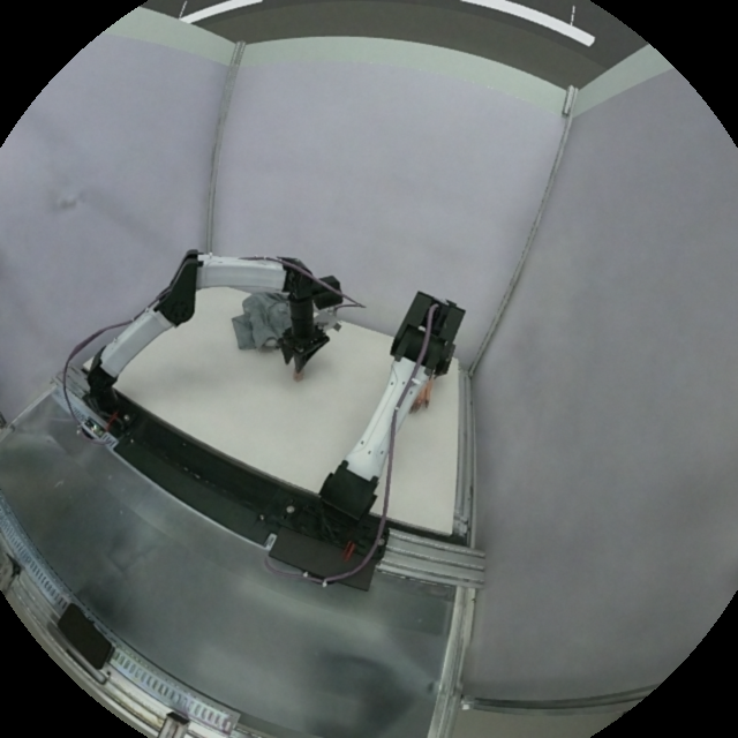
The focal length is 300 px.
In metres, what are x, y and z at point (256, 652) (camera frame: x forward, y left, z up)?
(0.275, 0.168, -0.424)

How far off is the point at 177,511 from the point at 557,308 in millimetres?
879

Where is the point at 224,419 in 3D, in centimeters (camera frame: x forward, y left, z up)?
(62.9, 33.8, -11.7)

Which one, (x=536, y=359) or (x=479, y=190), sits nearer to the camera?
(x=536, y=359)

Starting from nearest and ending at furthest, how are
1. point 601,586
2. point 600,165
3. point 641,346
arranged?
point 601,586 < point 641,346 < point 600,165

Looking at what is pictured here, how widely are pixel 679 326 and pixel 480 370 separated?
833 millimetres

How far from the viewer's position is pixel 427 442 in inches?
28.43

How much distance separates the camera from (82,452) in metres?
0.420

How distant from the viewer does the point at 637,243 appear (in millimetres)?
297

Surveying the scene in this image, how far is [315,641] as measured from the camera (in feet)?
1.029

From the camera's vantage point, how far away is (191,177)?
827mm

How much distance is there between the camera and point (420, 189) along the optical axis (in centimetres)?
83.6

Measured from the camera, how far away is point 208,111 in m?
0.698

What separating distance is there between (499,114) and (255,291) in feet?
3.821

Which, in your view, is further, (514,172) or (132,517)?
(514,172)

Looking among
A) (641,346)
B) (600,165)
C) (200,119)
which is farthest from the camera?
(200,119)

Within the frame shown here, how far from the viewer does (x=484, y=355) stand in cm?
103.4

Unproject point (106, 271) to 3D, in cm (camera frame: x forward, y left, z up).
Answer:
(64.7, 83.8, 31.1)

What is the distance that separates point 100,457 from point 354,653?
625 mm

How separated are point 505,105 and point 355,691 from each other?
1.431 metres

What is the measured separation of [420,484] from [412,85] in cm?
116.5

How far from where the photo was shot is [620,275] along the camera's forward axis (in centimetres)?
33.9
